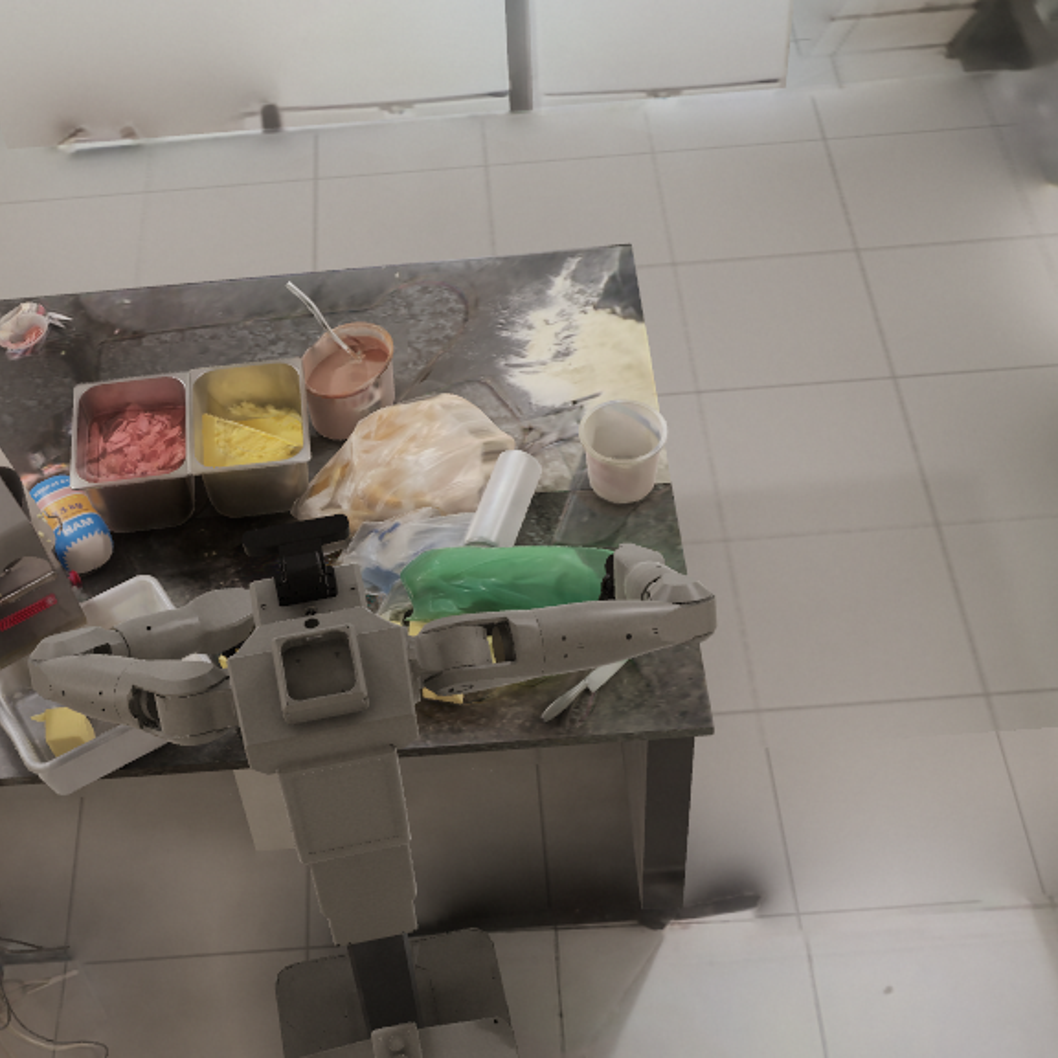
Tell me how wide the white plastic bucket is. [m] Reply in plain English.
=> The real width of the white plastic bucket is about 0.16 m.
From end to end, how long is the white plastic bucket in m? Reply in plain English.
=> At its longest, the white plastic bucket measures roughly 0.23 m.
